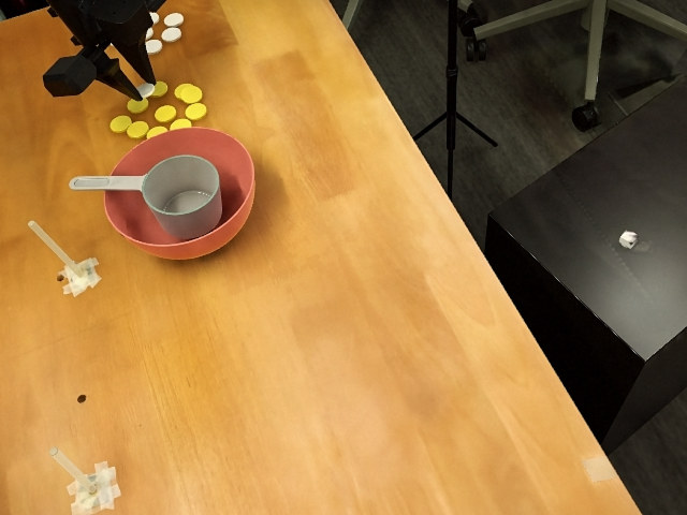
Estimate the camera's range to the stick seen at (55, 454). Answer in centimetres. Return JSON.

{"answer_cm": 62.0}

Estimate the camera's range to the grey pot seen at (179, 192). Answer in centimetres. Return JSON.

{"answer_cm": 87.1}

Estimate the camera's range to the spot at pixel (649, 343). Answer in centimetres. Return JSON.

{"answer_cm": 97.9}

